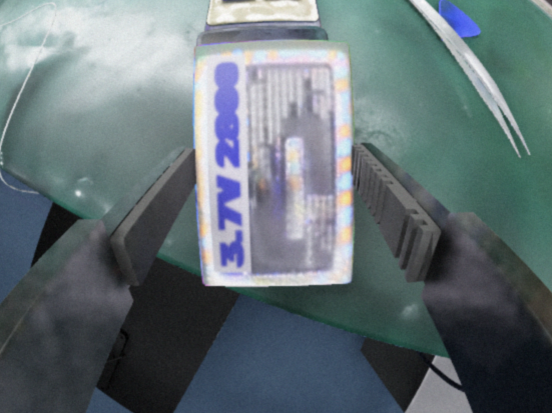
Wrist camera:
- lens-to-silver tweezers seen at [450, 40] distance: 14 centimeters.
- the spot at pixel [256, 188] distance from the silver tweezers seen at [450, 40]: 16 centimeters.
- deeper object, the spot at pixel [281, 155] vs the spot at pixel [444, 40]: The spot at pixel [444, 40].
- distance to the spot at pixel [182, 281] minus distance to the spot at pixel [284, 279]: 44 centimeters.
- the spot at pixel [147, 281] or the spot at pixel [389, 194] nearer camera: The spot at pixel [389, 194].
